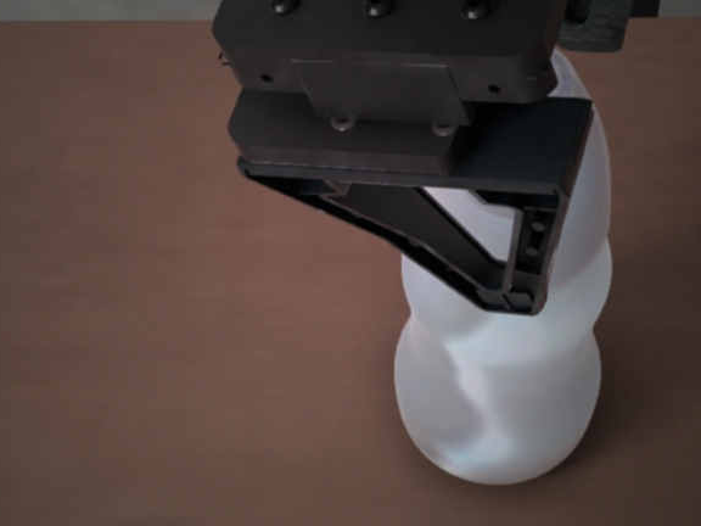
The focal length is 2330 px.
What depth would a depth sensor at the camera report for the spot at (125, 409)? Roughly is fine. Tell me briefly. The camera is 61 cm from the spot at (125, 409).
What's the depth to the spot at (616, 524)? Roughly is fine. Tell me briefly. Approximately 59 cm.
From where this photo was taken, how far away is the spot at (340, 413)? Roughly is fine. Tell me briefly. Roughly 61 cm.
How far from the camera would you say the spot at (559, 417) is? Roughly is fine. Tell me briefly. Estimated at 57 cm.
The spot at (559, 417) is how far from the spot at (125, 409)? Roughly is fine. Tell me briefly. Straight line: 12 cm.
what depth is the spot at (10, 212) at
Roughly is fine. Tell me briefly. Close to 64 cm.
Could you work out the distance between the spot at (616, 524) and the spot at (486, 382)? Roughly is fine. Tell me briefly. They're about 6 cm apart.
